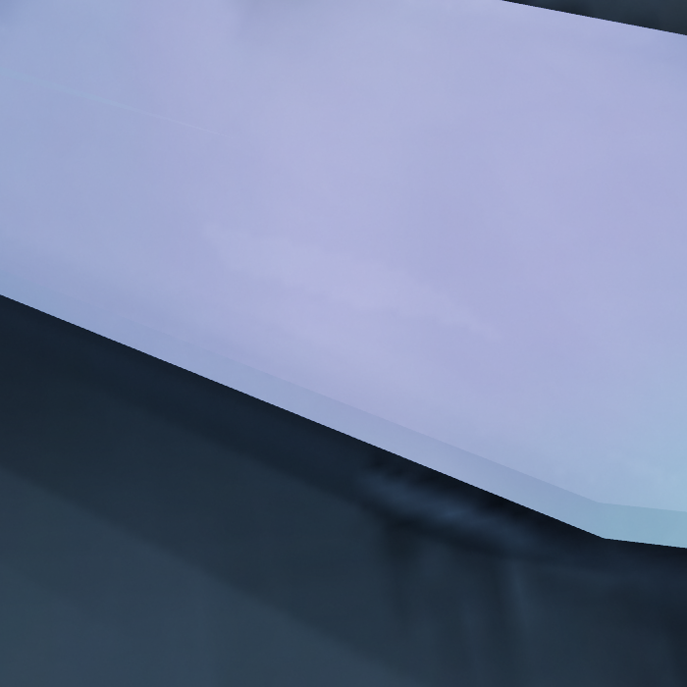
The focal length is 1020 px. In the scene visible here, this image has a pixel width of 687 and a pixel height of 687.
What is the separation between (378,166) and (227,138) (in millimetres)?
28

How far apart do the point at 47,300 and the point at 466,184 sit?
0.259ft

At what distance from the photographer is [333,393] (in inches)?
6.11

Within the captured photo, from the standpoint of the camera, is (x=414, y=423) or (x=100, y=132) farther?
(x=100, y=132)

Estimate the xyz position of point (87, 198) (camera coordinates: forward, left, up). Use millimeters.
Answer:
(177, 44, 25)

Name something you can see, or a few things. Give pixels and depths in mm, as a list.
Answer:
- pale lavender rounded slab [209, 181]: 170 mm

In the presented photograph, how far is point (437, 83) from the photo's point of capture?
0.16 m

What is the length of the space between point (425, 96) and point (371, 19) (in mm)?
18

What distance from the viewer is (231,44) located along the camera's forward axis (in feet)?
0.58

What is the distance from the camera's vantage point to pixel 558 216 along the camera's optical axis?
0.15 metres

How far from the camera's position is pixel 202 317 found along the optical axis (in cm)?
16.5

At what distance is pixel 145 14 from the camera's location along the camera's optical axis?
0.608 feet

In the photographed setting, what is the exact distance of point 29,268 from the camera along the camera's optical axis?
0.593 feet

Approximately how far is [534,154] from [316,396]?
0.05 m

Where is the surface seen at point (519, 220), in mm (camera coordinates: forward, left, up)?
(150, -25, 18)

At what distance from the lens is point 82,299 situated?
6.93 inches

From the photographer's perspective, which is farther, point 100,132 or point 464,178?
point 100,132
